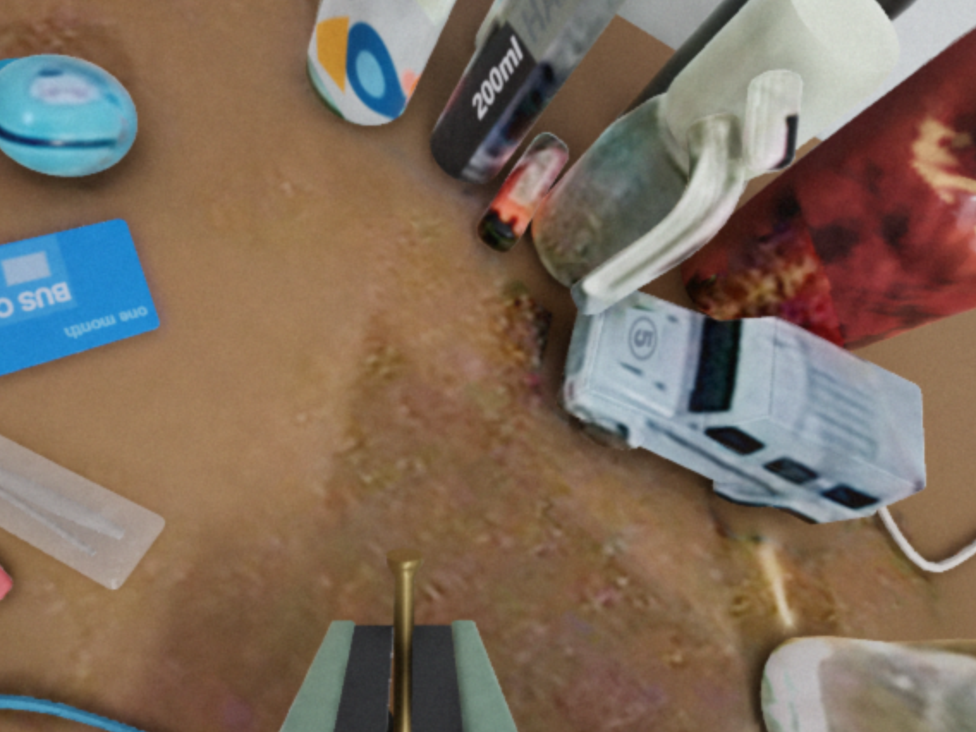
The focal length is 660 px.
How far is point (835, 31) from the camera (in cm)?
22.4
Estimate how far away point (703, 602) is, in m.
0.323
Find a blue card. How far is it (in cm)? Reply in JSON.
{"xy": [42, 322], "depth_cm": 26.8}
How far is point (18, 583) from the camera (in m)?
0.236
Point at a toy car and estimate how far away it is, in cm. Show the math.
Pixel: (674, 382)
Endpoints: (565, 360), (924, 454)
Size in pixels = sqrt((924 - 565)^2 + (454 - 360)^2) = 371 px
Real size ≈ 16.2 cm
Distance = focal length * real size / size in pixels = 660 * 16.2 / 371 = 28.8 cm
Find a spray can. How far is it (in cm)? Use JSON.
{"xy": [545, 43], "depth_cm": 27.9}
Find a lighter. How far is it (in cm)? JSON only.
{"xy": [538, 179], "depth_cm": 35.9}
